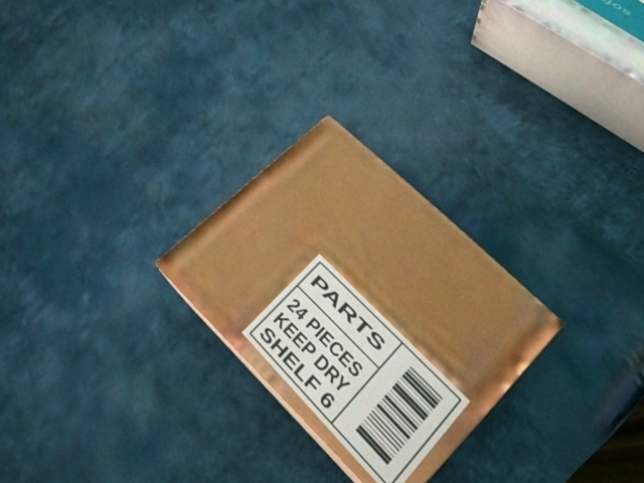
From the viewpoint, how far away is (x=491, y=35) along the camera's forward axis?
32.9 cm

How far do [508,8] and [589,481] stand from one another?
555 millimetres

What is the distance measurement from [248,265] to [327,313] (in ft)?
0.114

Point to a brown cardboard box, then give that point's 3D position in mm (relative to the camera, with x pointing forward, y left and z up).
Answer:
(321, 290), at (234, 0, -18)

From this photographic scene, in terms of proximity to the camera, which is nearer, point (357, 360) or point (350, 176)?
point (357, 360)

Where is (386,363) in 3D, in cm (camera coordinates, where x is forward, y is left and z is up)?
(22.3, -2.2, -4.2)

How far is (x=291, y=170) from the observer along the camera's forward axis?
0.830 ft

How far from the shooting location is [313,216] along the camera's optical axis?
245mm

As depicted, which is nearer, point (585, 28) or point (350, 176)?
point (350, 176)

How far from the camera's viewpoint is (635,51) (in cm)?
29.3

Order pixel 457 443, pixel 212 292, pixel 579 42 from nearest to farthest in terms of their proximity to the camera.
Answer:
pixel 457 443
pixel 212 292
pixel 579 42

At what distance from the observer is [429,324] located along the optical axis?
9.01 inches

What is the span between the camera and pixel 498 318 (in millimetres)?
229

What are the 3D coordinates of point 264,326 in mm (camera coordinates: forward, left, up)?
(229, 20, -30)

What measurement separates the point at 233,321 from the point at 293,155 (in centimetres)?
7.0

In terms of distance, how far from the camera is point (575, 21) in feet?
0.984

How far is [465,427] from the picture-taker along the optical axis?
21.5 centimetres
